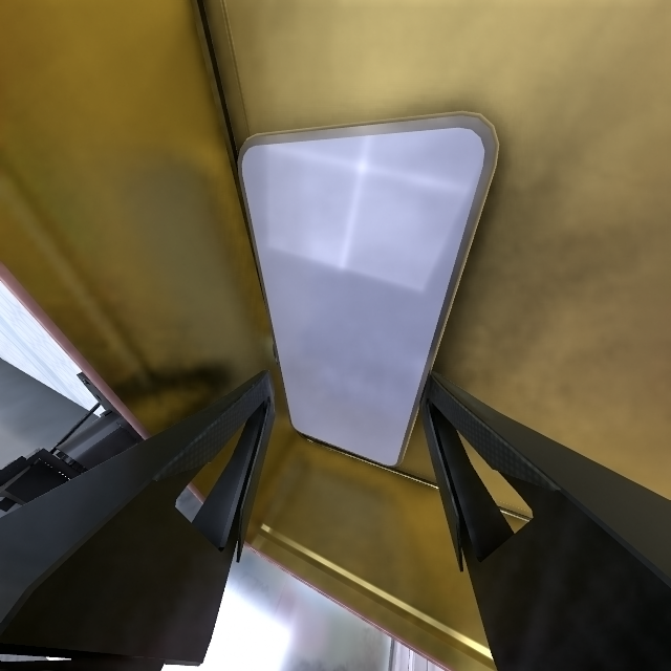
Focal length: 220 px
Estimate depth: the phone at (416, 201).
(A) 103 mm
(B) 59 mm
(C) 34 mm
B
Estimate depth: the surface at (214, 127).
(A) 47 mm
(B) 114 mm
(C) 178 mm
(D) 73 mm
D
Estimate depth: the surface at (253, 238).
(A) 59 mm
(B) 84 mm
B
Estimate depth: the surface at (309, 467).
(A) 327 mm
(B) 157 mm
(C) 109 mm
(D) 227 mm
B
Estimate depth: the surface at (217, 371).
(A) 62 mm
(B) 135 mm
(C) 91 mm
C
